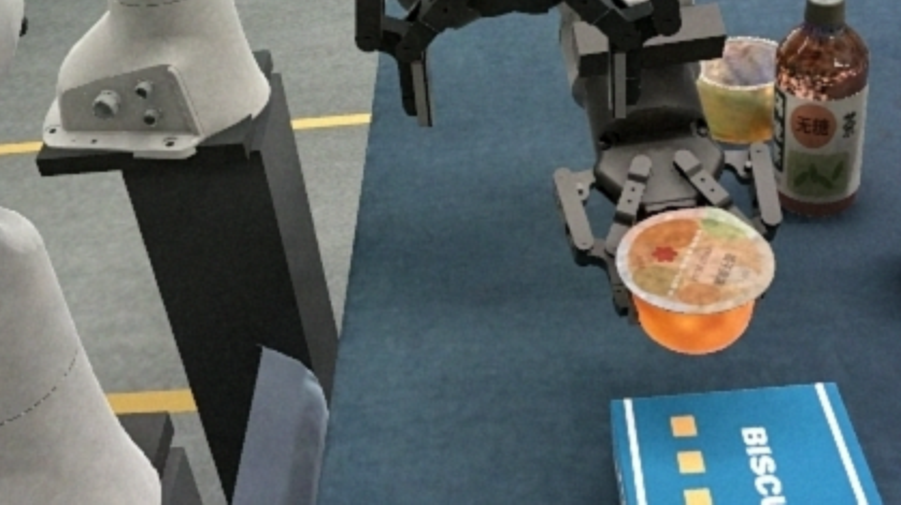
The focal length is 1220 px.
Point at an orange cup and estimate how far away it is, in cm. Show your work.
Position in the image: (684, 306)
Edge pixels: (635, 304), (769, 246)
Apparent span = sqrt((769 - 635)**2 + (304 - 246)**2) = 146 px
Physical span ~ 8.5 cm
Distance from the camera = focal length * physical span / apparent span = 1220 * 8.5 / 146 = 71.0 cm
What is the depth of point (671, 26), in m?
0.547
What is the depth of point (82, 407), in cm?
71.9
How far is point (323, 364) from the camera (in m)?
1.364
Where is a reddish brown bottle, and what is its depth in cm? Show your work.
Position in the image: (816, 181)
Edge pixels: (772, 116), (863, 121)
Apparent span = sqrt((863 - 772)**2 + (121 - 116)**2) = 91 px
Physical span ~ 6.5 cm
Distance from the camera = focal length * physical span / apparent span = 1220 * 6.5 / 91 = 87.1 cm
